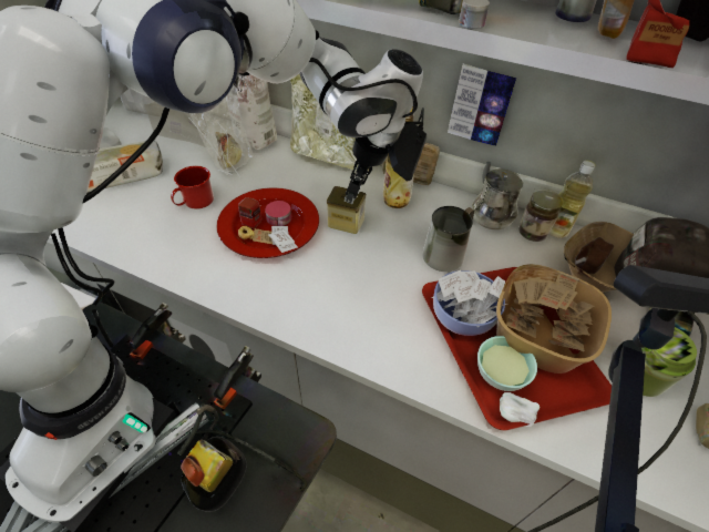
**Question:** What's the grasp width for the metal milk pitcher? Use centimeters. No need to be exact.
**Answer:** 9 cm

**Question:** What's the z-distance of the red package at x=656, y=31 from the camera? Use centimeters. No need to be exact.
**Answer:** 70 cm

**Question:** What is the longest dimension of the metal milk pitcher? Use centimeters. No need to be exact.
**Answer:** 16 cm

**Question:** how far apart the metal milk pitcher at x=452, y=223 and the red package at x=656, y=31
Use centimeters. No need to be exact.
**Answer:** 52 cm

